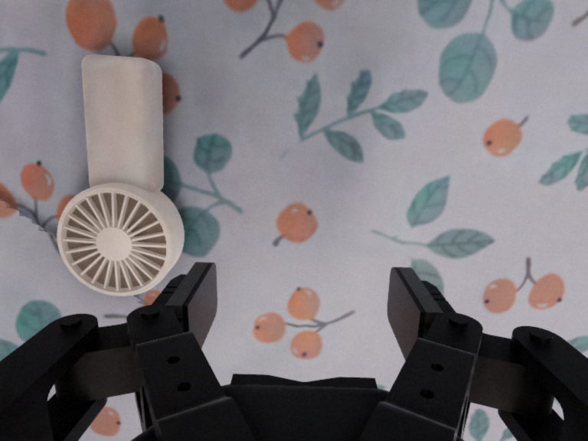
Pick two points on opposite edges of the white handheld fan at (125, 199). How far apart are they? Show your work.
Actual size: about 12.6 cm
Edge pixels: (111, 295), (146, 58)
Apparent size = sqrt((146 - 111)^2 + (295 - 58)^2) = 240 px
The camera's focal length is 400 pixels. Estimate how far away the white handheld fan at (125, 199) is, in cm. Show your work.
Distance = focal length * actual size / apparent size = 400 * 12.6 / 240 = 21.0 cm
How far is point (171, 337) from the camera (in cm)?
8.8
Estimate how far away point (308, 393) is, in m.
0.080
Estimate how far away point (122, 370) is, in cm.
10.3
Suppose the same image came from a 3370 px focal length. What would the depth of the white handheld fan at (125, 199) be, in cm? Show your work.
Distance = focal length * actual size / apparent size = 3370 * 12.6 / 240 = 176.9 cm
